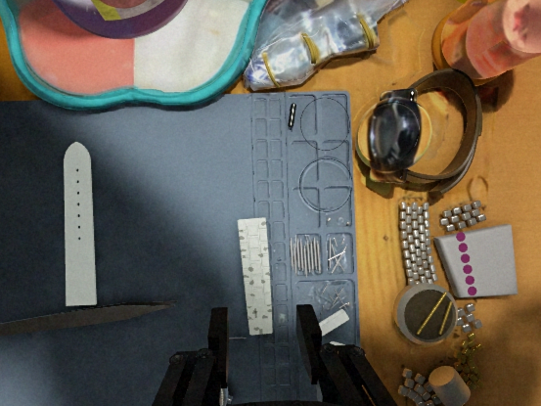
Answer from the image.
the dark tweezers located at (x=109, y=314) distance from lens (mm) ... 224
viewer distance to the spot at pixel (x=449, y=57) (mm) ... 231
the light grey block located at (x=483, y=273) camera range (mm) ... 244
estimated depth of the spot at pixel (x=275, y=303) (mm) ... 241
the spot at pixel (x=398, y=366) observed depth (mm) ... 251
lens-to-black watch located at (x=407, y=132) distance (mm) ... 218
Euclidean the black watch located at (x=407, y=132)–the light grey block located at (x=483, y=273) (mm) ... 101
